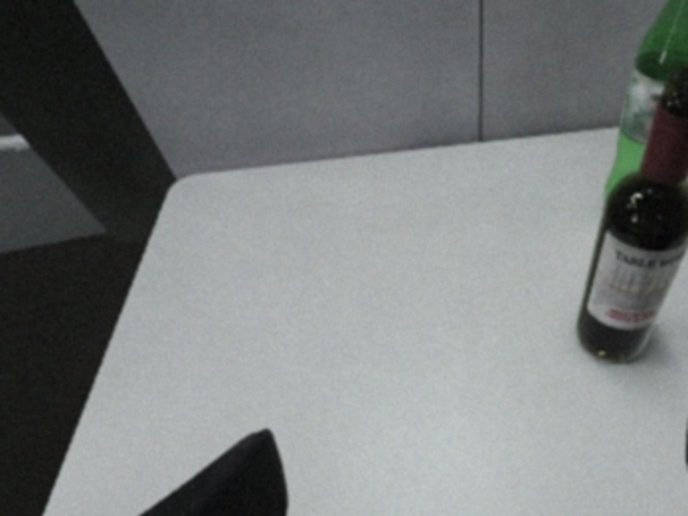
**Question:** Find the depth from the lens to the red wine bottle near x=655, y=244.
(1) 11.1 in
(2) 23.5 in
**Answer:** 1

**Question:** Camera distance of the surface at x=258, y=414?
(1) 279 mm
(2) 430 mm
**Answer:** 2

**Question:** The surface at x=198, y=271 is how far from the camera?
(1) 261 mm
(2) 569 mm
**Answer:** 2

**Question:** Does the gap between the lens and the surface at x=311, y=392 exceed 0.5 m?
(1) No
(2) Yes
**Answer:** 1

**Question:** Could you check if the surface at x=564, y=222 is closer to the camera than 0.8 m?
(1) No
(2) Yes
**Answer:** 2

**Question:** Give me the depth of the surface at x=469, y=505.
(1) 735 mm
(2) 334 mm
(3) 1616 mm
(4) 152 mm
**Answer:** 2

